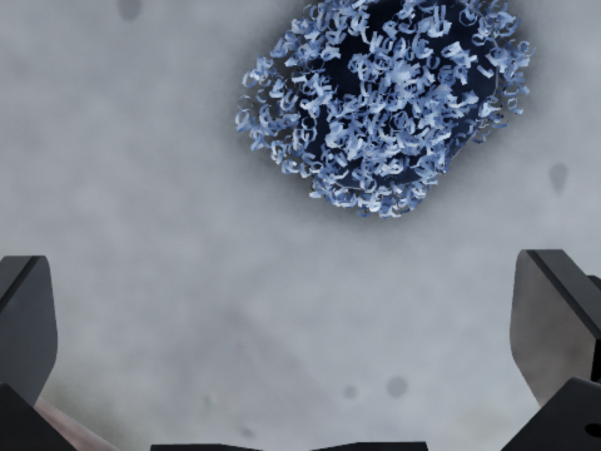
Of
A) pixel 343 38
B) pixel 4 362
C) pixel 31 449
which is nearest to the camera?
pixel 31 449

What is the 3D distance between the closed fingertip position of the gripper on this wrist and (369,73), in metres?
0.082

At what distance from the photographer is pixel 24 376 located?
0.431ft

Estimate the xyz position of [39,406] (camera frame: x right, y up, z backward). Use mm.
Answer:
(-80, -56, -246)

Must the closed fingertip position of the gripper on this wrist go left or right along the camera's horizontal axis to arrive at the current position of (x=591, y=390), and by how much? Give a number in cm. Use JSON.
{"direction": "right", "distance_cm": 3.5}

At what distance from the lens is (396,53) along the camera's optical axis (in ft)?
0.693

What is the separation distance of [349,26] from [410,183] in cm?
5.1

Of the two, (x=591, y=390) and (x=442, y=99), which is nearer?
(x=591, y=390)

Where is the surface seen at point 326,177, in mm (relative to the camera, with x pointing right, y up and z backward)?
(7, 13, -226)

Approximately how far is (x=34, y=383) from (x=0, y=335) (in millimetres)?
20

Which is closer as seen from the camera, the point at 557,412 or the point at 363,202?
the point at 557,412

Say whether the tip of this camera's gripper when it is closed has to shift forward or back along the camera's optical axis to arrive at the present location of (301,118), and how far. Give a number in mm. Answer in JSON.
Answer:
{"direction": "forward", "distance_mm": 70}

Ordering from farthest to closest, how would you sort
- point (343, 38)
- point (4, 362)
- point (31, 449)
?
point (343, 38) > point (4, 362) > point (31, 449)

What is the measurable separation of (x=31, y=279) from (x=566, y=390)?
0.290 ft

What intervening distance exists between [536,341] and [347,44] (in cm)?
10.7

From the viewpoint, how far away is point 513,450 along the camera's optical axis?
7.9 cm

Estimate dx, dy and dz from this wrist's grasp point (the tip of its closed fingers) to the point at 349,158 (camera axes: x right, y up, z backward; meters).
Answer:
(0.017, 0.030, -0.064)

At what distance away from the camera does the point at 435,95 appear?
0.215 metres

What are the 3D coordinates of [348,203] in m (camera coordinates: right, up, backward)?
(0.014, 0.006, -0.235)

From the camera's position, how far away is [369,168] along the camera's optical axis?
22.7 cm

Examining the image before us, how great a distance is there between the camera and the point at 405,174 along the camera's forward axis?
9.04 inches

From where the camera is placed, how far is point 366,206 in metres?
0.236

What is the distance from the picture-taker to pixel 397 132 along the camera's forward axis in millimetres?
221

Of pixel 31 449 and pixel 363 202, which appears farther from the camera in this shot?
pixel 363 202

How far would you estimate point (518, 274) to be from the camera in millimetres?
148

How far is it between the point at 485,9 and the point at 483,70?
0.026 meters
